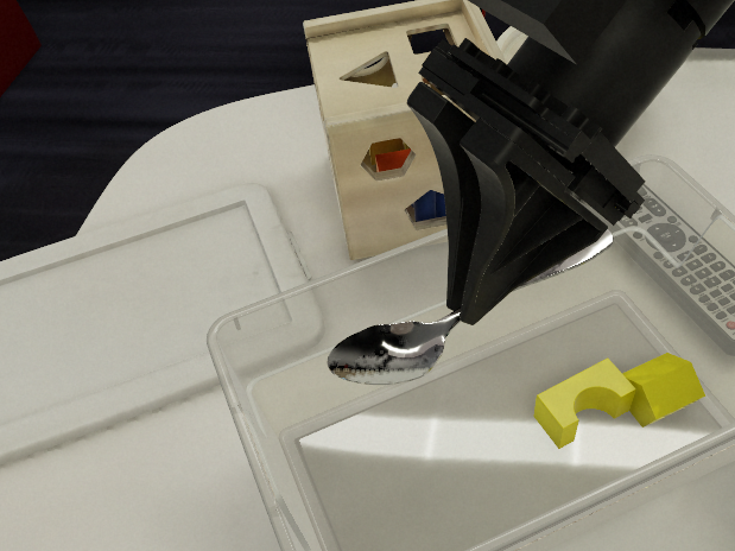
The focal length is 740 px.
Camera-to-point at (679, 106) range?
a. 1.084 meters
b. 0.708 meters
b. 0.708 meters
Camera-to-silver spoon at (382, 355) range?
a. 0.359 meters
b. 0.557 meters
a. 0.359 meters
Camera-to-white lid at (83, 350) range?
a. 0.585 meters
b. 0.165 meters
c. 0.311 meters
a. 0.585 meters
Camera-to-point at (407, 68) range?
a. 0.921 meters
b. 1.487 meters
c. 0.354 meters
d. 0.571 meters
d. 0.571 meters
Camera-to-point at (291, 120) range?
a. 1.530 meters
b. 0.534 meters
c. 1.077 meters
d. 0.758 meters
d. 0.758 meters
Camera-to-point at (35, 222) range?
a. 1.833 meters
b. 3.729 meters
a. 1.833 meters
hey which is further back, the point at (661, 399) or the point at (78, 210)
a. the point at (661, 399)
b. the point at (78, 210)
b. the point at (78, 210)
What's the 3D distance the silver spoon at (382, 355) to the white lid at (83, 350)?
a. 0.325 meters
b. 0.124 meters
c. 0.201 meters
a. 0.325 meters
